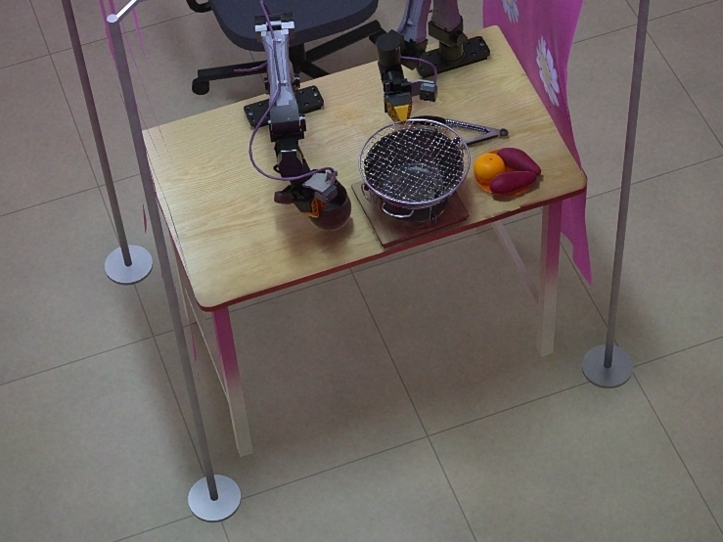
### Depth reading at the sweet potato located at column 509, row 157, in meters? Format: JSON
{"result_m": 4.58}

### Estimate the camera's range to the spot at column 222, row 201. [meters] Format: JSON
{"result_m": 4.60}

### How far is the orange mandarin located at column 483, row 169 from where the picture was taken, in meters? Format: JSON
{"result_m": 4.55}

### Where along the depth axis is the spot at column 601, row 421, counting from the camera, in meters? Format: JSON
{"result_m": 5.03}

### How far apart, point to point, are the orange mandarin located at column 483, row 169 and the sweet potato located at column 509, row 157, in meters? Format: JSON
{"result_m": 0.08}

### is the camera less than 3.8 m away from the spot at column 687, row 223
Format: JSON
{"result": false}

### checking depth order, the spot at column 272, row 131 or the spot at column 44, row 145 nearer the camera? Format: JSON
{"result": "spot at column 272, row 131"}

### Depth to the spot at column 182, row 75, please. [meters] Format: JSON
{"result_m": 5.89}

